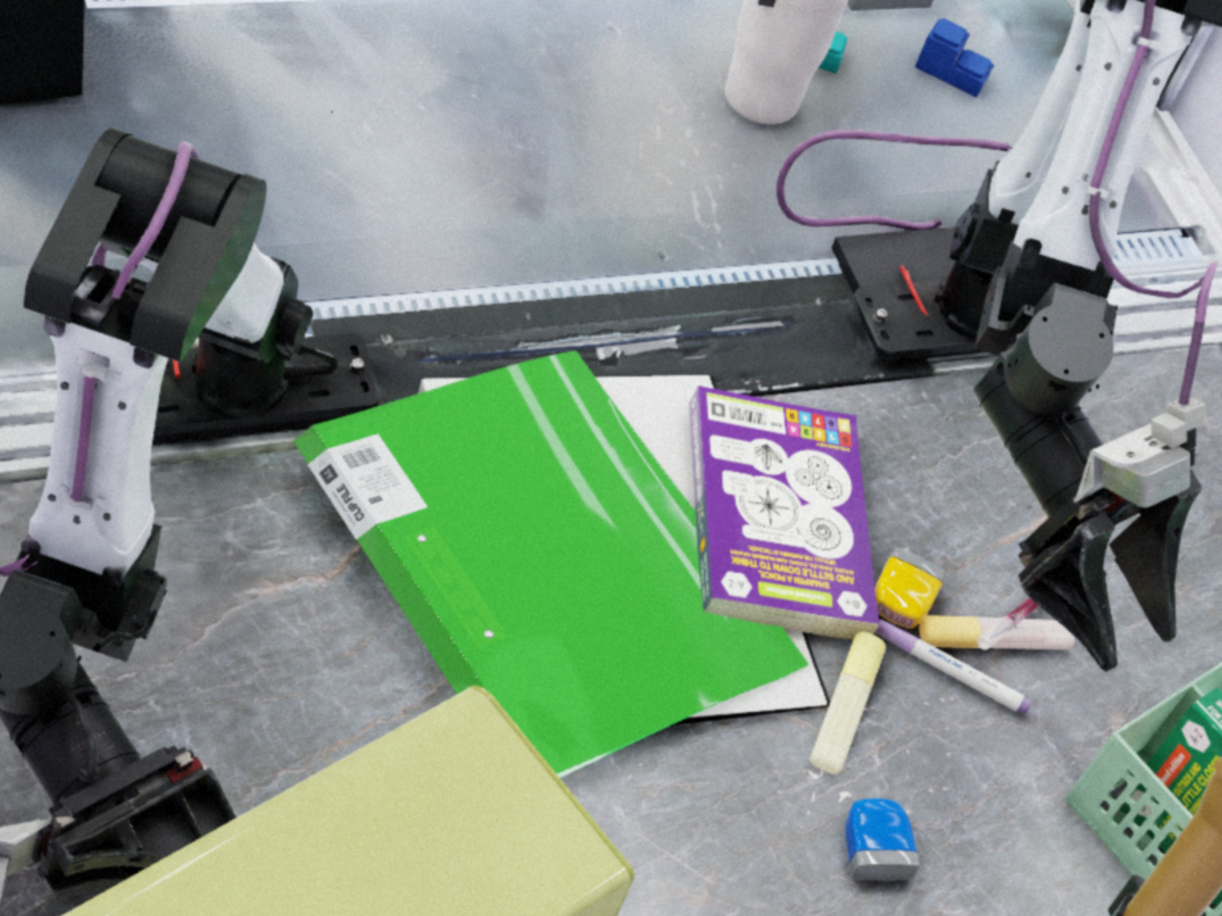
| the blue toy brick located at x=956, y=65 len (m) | 0.07 |
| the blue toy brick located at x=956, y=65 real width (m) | 0.05 |
